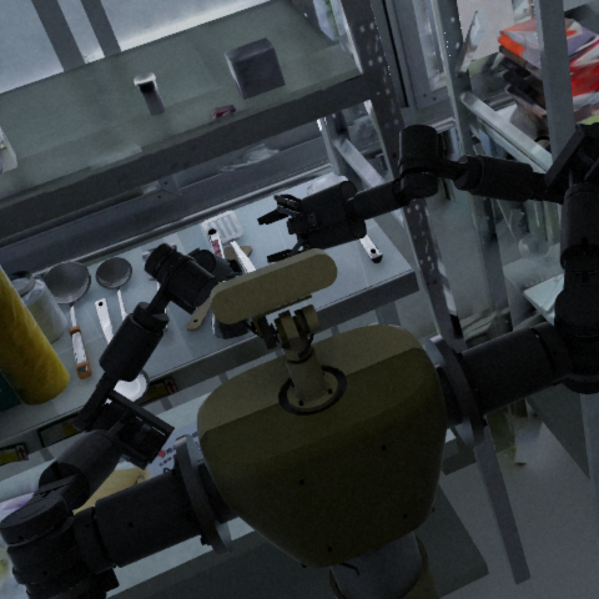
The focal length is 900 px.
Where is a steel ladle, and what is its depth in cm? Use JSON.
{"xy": [75, 278], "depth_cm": 194.9}
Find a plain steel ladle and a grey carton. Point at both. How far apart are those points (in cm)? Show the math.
Plain steel ladle: at (116, 276), depth ≈ 194.6 cm
Grey carton: at (248, 70), depth ≈ 147.5 cm
Offset in the image plane ≈ 49.0 cm
Depth offset = 194.6 - 147.5 = 47.1 cm
Total distance = √(offset in the image plane² + depth offset²) = √(49.0² + 47.1²) = 68.0 cm
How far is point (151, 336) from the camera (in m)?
1.420
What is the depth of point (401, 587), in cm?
134.1
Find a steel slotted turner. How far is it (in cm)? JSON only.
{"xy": [241, 257], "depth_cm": 186.1}
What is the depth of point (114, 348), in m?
1.421
